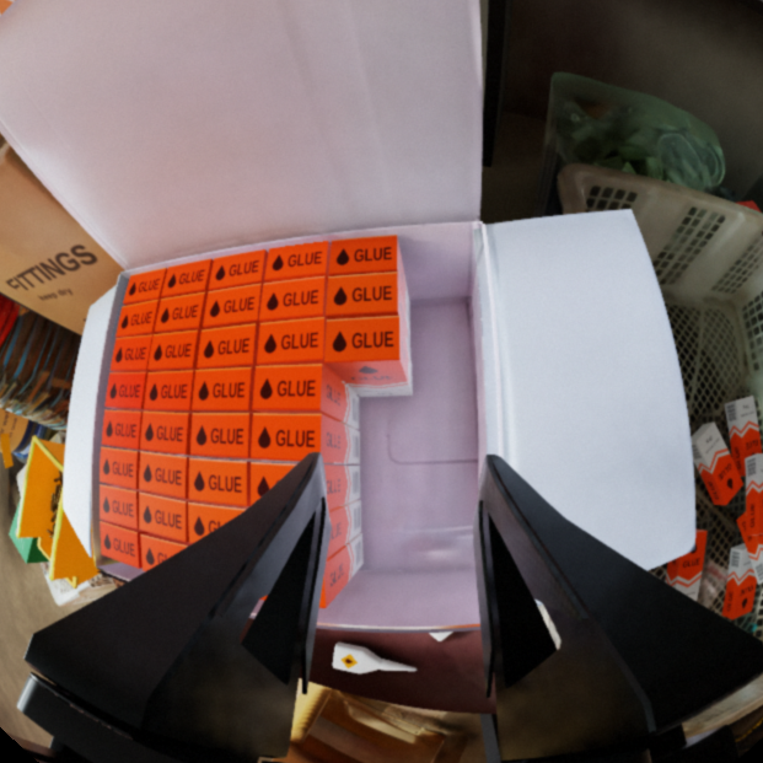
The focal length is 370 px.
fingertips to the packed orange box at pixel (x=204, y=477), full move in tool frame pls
Left 10.1 centimetres, down 6.5 centimetres, forward 4.9 centimetres

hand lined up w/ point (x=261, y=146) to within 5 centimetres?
No

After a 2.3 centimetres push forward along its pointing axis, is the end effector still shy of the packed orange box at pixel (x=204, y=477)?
Yes

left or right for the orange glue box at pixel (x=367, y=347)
Left

